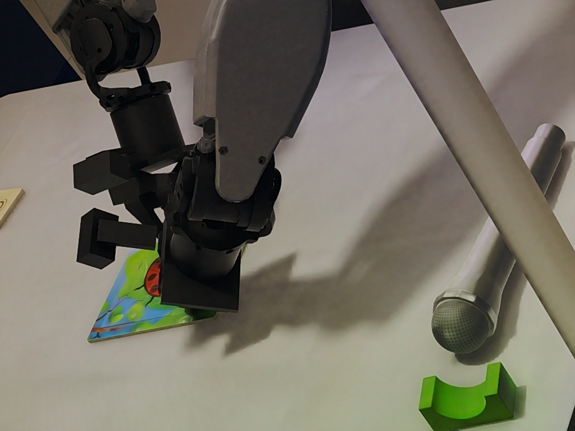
(1) For this image, determine the depth of the wooden insect peg puzzle board at 13,196.
[A] 323 cm [B] 647 cm [C] 161 cm
Solution: C
(2) Of the ladybug puzzle board at 174,321 and the green arch building block at 485,406, which one is farther from the camera?
[A] the green arch building block [B] the ladybug puzzle board
Solution: B
(3) Which object, pixel 110,29 or pixel 445,335, has more distance to the camera?
[A] pixel 110,29 [B] pixel 445,335
Solution: A
(4) Please tell me the depth of pixel 436,323 as seen from the camera.
[A] 30 cm [B] 56 cm [C] 104 cm
Solution: C
(5) Tell me how far into the scene the silver microphone at 475,303 sits, measured from the camera.
[A] 103 cm [B] 55 cm [C] 194 cm
Solution: A
(6) Is pixel 111,312 at less than 200 cm from the camera?
[A] Yes [B] No
Solution: A
(7) What's the 3D distance the ladybug puzzle board at 174,321 to the silver microphone at 475,303?
[A] 71 cm [B] 34 cm
Solution: B
